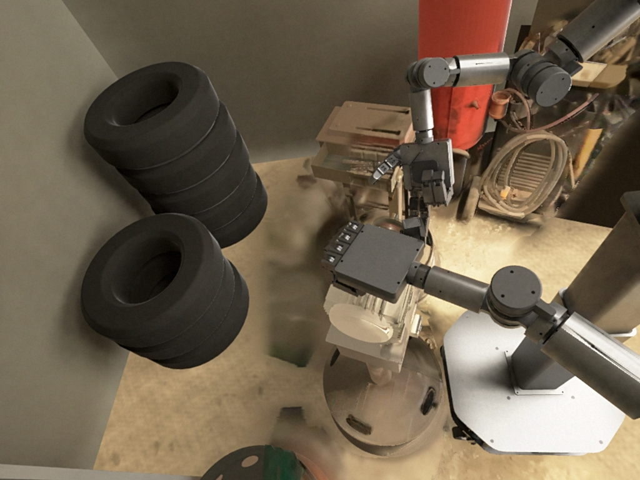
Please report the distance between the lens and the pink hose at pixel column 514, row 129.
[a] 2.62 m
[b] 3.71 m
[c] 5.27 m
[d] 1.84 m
[d] 1.84 m
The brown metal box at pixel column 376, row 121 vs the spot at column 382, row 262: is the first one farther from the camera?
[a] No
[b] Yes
[b] Yes
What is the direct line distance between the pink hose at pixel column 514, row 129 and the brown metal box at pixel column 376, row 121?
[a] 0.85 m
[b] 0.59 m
[a] 0.85 m
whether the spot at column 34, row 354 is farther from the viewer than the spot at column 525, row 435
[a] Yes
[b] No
[a] Yes
